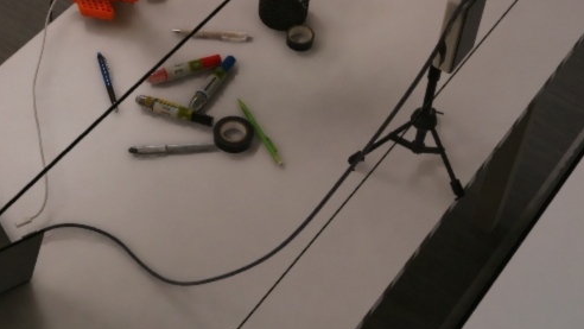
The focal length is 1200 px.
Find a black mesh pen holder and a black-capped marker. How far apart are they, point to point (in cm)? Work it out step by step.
Black mesh pen holder: at (280, 18), depth ≈ 204.0 cm
Black-capped marker: at (176, 108), depth ≈ 192.3 cm
Offset across the image ≈ 23.5 cm
Depth offset = 204.0 − 192.3 = 11.7 cm
Straight-line distance = √(offset across the image² + depth offset²) = √(23.5² + 11.7²) = 26.3 cm
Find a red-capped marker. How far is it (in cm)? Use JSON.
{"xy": [158, 74], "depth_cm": 197.4}
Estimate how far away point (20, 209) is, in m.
1.819
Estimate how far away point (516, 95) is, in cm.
196.0
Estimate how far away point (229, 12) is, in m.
2.097
